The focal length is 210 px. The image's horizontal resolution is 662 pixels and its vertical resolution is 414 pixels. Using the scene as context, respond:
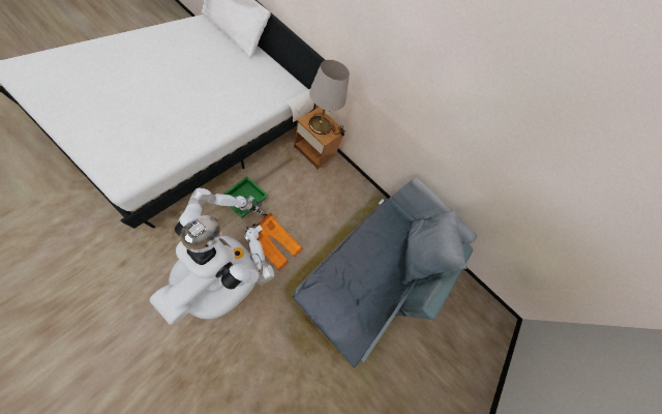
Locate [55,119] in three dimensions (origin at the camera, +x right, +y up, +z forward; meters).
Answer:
(-1.946, 0.617, 1.477)

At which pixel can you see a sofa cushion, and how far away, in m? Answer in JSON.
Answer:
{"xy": [422, 252], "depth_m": 1.787}

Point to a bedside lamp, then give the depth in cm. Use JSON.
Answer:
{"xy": [323, 85], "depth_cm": 166.3}

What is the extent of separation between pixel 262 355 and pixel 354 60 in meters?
2.565

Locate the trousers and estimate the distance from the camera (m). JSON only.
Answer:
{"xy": [269, 228], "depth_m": 2.069}

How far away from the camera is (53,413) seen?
4.263 ft

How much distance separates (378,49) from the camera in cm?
162.3

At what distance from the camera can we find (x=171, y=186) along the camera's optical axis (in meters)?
1.641

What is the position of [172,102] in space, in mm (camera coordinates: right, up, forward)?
(-1337, 875, 1762)

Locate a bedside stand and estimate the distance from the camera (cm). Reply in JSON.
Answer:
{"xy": [318, 143], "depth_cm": 216.8}

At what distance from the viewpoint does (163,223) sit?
6.132 ft

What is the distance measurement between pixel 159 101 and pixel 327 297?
6.944 ft

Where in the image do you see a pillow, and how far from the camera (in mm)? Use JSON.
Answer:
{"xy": [248, 25], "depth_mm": 2040}

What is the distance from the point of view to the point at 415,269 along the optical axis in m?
1.815

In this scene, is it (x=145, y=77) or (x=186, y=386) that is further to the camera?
(x=145, y=77)

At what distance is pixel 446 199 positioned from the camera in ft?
6.718

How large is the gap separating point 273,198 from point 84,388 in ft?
6.032

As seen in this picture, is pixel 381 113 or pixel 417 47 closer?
pixel 417 47

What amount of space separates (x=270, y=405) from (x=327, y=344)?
0.571 metres

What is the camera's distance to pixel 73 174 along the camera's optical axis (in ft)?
6.049

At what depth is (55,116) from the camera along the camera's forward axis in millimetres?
1486
